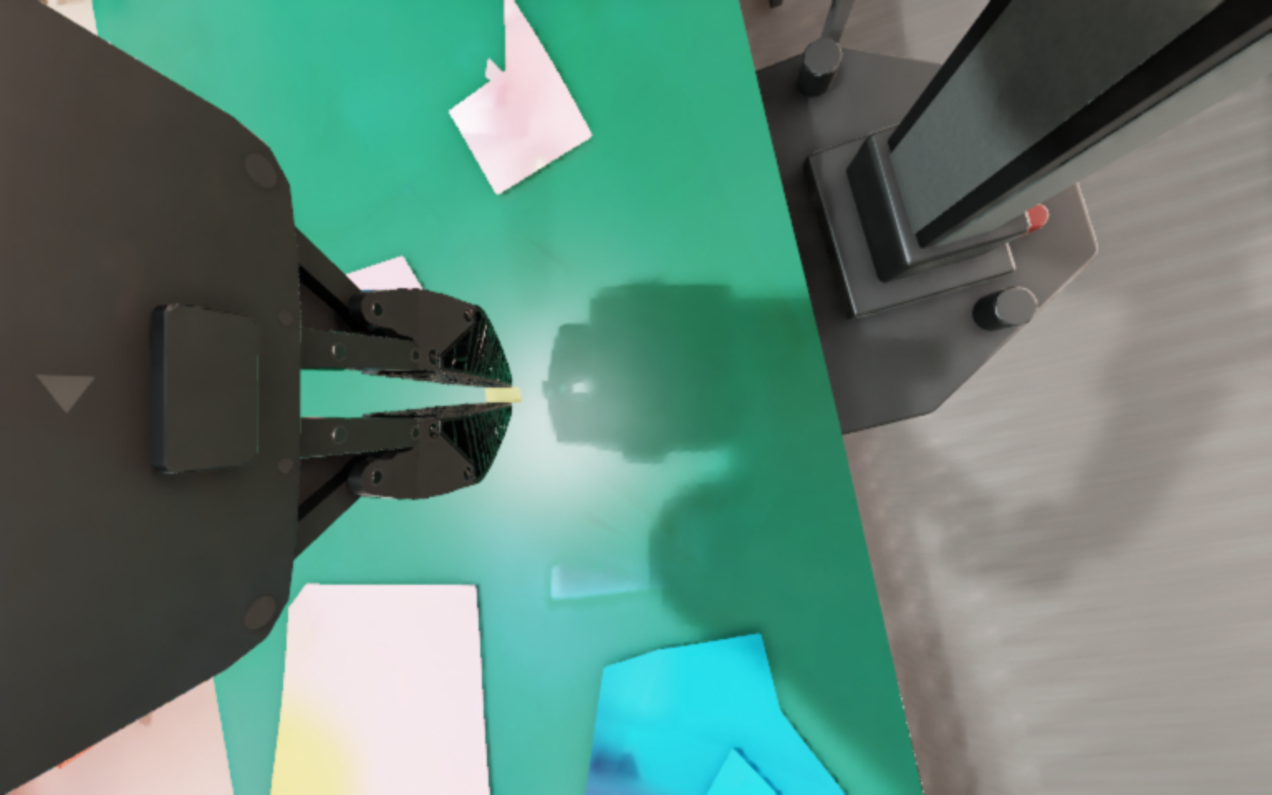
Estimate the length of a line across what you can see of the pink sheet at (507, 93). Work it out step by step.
True span ≈ 6.3 cm
Edge pixels: (455, 124), (554, 67)
Span in pixels = sqrt((554 - 455)^2 + (124 - 67)^2) = 114 px
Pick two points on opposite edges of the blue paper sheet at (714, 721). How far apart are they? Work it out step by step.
True span ≈ 7.2 cm
Edge pixels: (714, 641), (714, 780)
Span in pixels = 780 - 641 = 139 px
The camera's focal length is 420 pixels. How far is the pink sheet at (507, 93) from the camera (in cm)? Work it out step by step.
Distance = focal length * true span / span in pixels = 420 * 6.3 / 114 = 23.2 cm
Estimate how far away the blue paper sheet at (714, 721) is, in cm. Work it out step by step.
Distance = focal length * true span / span in pixels = 420 * 7.2 / 139 = 21.8 cm
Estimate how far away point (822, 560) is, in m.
0.21
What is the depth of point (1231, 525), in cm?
80.1
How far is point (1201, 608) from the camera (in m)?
0.81
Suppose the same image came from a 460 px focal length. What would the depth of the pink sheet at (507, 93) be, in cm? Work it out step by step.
Distance = focal length * true span / span in pixels = 460 * 6.3 / 114 = 25.4 cm
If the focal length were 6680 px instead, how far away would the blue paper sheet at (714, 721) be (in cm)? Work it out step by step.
Distance = focal length * true span / span in pixels = 6680 * 7.2 / 139 = 346.0 cm
